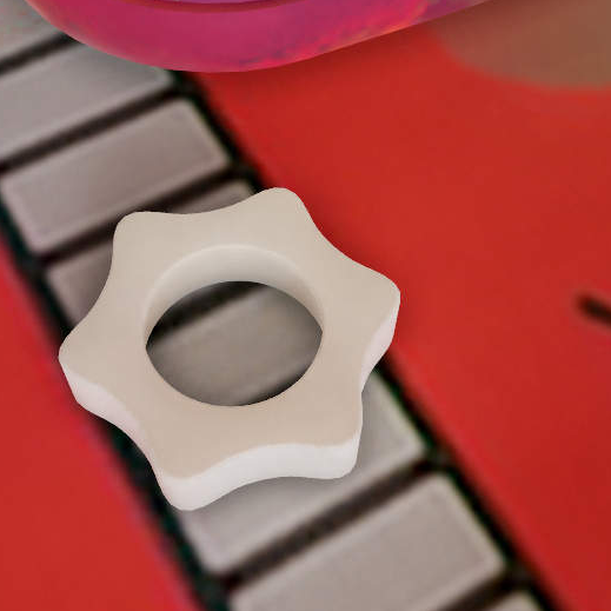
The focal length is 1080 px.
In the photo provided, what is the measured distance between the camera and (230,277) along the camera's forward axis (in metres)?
0.20

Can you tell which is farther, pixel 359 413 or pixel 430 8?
pixel 430 8

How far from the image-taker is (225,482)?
175 millimetres

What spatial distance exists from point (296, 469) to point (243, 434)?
0.01 meters

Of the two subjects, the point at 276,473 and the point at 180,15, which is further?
the point at 180,15

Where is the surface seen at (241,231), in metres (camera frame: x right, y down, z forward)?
(-0.011, -0.013, 0.188)

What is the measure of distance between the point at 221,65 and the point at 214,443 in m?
0.08

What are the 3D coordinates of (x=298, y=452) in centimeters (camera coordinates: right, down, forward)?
(-0.1, 2.4, 17.2)

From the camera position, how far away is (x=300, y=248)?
187mm

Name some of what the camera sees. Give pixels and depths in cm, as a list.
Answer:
- white plastic locking nut (172, 437): 17.0 cm

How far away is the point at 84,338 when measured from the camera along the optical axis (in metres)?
0.18

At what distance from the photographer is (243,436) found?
0.17m

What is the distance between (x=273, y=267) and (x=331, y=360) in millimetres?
26

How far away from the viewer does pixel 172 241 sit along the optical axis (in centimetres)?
18.7

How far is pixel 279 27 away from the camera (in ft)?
0.67

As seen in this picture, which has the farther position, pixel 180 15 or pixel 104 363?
pixel 180 15

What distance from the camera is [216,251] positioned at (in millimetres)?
188
